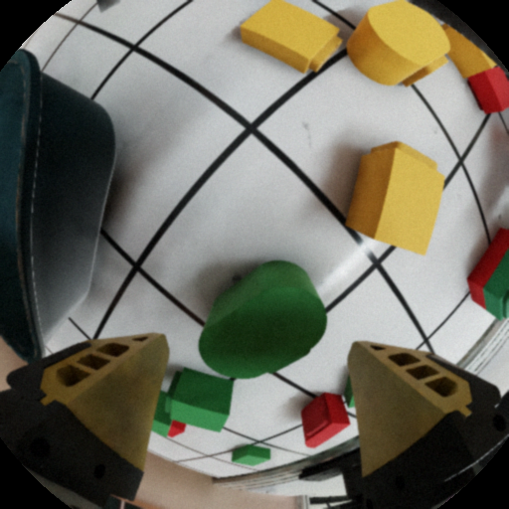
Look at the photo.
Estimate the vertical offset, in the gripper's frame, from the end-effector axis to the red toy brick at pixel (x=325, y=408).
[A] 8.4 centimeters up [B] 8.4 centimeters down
[B]
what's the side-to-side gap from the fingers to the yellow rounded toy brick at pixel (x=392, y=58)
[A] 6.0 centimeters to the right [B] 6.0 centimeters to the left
[A]
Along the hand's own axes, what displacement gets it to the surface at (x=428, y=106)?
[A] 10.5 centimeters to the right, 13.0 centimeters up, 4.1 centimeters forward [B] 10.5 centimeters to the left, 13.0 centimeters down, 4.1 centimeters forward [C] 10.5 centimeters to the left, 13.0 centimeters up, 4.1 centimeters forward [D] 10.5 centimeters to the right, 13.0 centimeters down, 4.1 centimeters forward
[A]
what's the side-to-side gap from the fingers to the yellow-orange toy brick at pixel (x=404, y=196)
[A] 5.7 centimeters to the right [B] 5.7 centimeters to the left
[A]
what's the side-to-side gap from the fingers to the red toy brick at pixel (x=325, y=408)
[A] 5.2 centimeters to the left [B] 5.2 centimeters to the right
[B]
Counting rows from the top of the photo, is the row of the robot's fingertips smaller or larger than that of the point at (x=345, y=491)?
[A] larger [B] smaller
[B]
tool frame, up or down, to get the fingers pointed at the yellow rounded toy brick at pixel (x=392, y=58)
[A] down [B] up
[B]
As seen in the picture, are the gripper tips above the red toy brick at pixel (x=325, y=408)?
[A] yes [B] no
[A]
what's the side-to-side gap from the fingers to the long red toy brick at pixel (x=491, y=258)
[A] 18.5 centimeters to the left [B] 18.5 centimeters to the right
[B]
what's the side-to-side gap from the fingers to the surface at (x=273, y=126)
0.6 centimeters to the right
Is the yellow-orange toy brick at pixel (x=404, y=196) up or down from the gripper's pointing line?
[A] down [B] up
[B]
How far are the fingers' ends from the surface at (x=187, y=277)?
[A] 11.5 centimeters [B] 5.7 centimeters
[B]
